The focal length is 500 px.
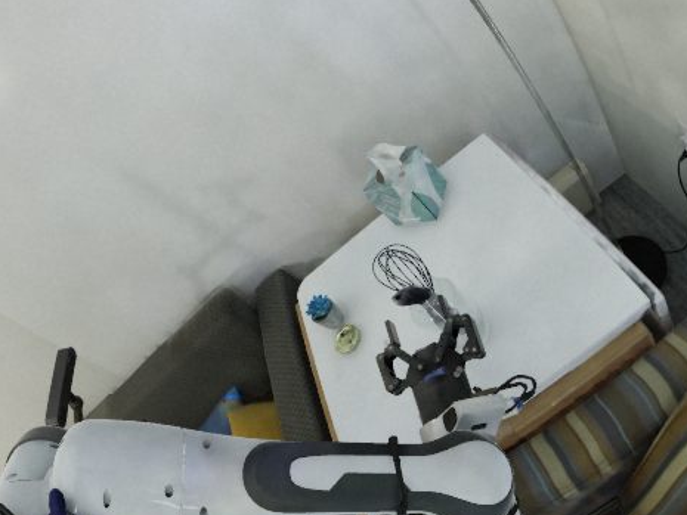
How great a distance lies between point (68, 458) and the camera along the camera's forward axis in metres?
0.336

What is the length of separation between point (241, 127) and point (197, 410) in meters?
0.859

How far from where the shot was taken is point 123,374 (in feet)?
5.243

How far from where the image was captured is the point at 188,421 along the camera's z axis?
147.8cm

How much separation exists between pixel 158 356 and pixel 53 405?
2.121 ft

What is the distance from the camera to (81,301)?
1.376 m

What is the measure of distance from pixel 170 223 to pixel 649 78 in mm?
1260

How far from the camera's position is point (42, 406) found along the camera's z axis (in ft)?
5.273

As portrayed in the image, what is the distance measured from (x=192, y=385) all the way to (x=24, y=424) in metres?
0.921

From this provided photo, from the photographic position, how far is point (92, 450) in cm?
34.4

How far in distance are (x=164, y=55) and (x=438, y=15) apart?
2.137ft

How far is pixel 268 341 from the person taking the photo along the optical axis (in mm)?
1311

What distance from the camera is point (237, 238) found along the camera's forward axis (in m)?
1.382

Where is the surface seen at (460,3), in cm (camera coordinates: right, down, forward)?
(26.7, -63.0, 108.9)

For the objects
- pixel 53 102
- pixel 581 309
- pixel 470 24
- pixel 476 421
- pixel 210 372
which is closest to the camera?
pixel 476 421

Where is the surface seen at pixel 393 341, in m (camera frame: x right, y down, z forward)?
(0.069, 0.116, 0.677)

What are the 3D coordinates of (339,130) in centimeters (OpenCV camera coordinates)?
(-1.6, -32.5, 125.0)

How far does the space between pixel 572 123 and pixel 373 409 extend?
1075 millimetres

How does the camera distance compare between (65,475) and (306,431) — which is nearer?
(65,475)

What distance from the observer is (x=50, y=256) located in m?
1.256

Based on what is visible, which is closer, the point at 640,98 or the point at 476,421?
the point at 476,421

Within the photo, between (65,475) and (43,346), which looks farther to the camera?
(43,346)

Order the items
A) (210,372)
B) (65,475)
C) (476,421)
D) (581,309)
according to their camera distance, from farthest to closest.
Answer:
1. (210,372)
2. (581,309)
3. (476,421)
4. (65,475)
